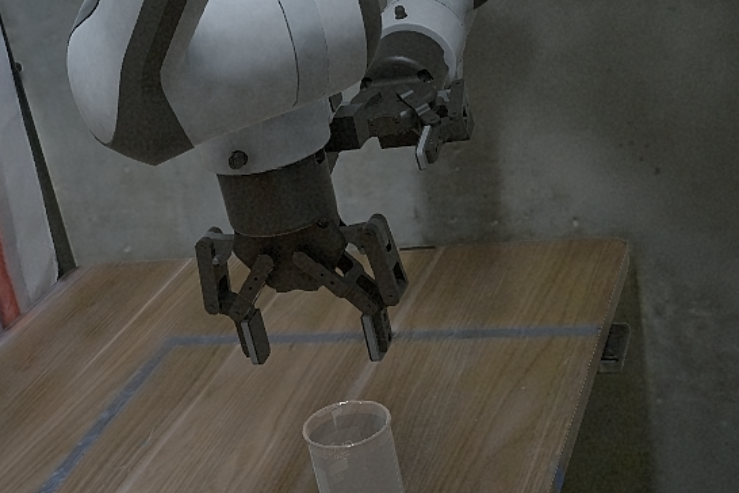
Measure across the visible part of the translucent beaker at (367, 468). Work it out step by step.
True size ≈ 6.9 cm
Endpoints: (315, 478), (399, 463)
Size in pixels = √((399 − 315)² + (478 − 463)²) = 85 px
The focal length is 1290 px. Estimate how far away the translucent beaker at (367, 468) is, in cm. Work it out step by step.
Distance = focal length × true size / size in pixels = 1290 × 6.9 / 85 = 104.7 cm
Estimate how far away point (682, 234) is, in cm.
142.9
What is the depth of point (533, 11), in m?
1.387
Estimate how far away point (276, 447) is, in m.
1.217
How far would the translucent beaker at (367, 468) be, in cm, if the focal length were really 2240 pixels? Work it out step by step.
Distance = focal length × true size / size in pixels = 2240 × 6.9 / 85 = 181.8 cm
